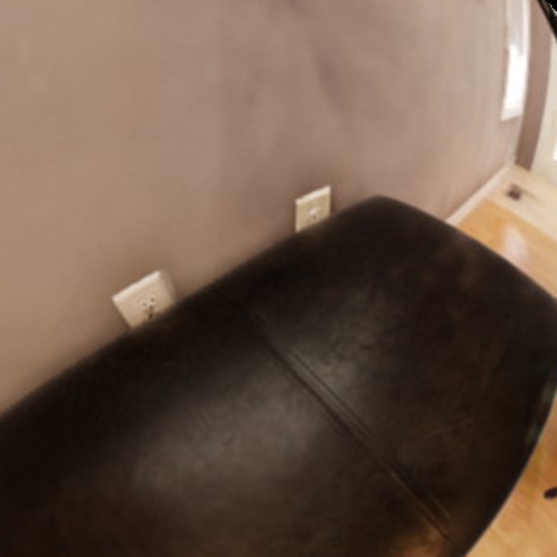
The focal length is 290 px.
(1) In three-dimensional space, how far apart are the dark bench located at <70, 518> and the surface at <83, 392>?
(A) 14.3 cm (B) 7.3 cm
Solution: (A) 14.3 cm
(2) I'm trying to figure out if the dark bench located at <70, 518> or the surface at <426, 337> is closer to the camera. Which?
(A) the dark bench located at <70, 518> (B) the surface at <426, 337>
Solution: (A) the dark bench located at <70, 518>
(3) Can you tell how far the surface at <360, 93> is from the camera?
(A) 42.1 cm (B) 86.3 cm
Solution: (A) 42.1 cm
(4) In terms of depth, which comes first from the camera: the surface at <83, 392> or the surface at <154, 460>?
(A) the surface at <83, 392> (B) the surface at <154, 460>
Solution: (B) the surface at <154, 460>
(5) Can you measure the surface at <188, 378> to the surface at <360, 93>?
(A) 49.8 cm (B) 74.6 cm
Solution: (A) 49.8 cm
(6) What is the depth value of the surface at <188, 378>?
(A) 26.6 cm (B) 12.6 cm
Solution: (A) 26.6 cm
